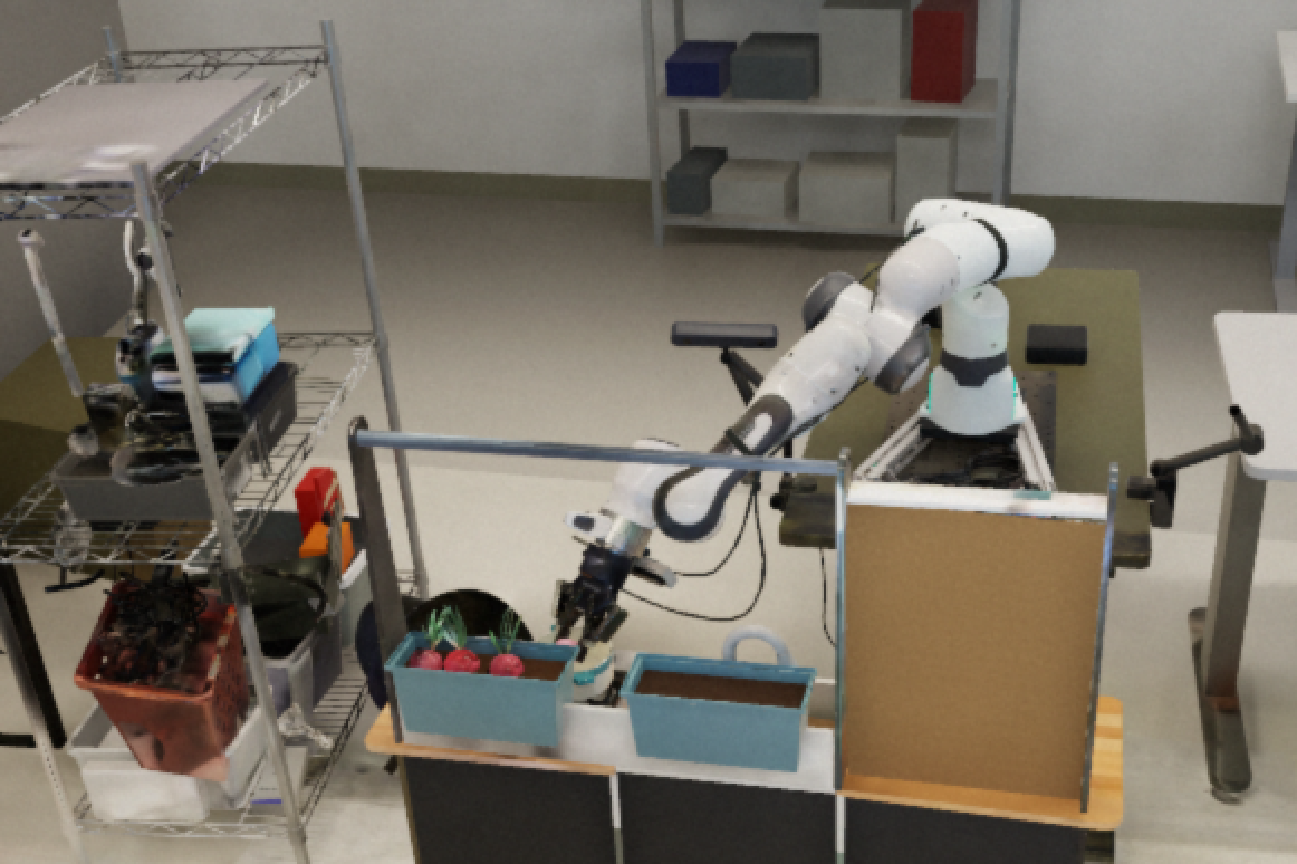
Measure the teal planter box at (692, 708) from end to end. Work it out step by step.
Real span: about 25.1 cm
Opposite edges: (627, 702), (808, 720)
Span in the image = sqrt((808 - 627)^2 + (720 - 702)^2) = 182 px
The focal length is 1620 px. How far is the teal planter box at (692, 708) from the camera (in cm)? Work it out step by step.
Depth = focal length * real span / span in the image = 1620 * 25.1 / 182 = 223.4 cm
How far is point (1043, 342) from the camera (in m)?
3.175
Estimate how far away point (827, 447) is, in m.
2.920
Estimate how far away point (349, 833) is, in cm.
313.1
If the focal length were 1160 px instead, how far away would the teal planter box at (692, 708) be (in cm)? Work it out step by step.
Depth = focal length * real span / span in the image = 1160 * 25.1 / 182 = 160.0 cm
